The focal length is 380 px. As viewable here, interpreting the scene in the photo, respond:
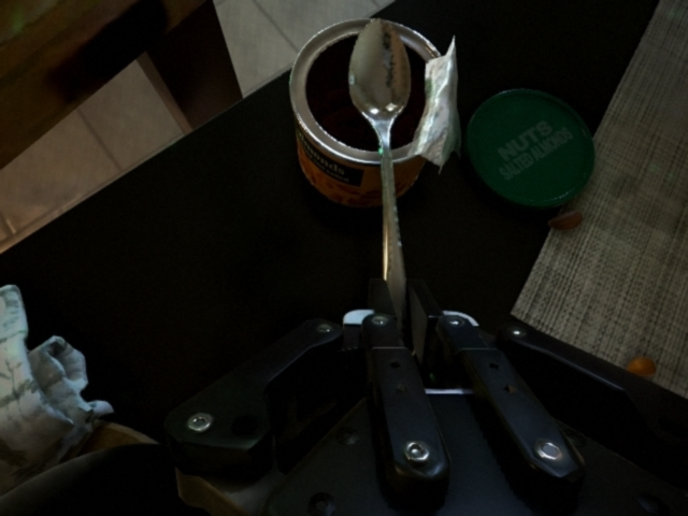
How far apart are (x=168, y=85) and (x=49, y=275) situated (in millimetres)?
308

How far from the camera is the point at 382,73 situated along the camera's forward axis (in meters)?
0.208

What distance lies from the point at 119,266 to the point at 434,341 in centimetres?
19.4

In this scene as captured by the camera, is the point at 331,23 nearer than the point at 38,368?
No

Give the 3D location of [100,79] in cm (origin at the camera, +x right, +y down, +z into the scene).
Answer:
(-23.1, -17.0, 35.8)

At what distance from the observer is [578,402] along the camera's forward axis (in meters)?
0.106

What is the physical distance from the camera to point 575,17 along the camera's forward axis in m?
0.290

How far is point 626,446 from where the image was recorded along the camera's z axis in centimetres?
9.1

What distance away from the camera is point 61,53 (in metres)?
0.315

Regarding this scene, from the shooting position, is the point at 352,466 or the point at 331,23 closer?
the point at 352,466

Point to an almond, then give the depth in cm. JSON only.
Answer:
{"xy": [567, 224], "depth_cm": 24.3}

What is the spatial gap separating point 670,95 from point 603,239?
0.427ft

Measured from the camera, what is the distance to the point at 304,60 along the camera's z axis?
19.8cm

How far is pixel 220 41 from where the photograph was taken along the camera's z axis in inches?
18.12

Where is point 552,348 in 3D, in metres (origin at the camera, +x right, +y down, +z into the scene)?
(0.062, 0.027, 0.113)

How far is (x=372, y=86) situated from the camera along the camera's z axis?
20.8cm

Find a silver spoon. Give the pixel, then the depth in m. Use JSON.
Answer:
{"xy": [390, 87], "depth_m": 0.207}

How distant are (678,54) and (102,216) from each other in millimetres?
425

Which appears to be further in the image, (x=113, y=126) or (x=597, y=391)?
(x=113, y=126)

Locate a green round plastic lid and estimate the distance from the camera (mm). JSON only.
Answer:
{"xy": [504, 157], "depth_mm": 252}
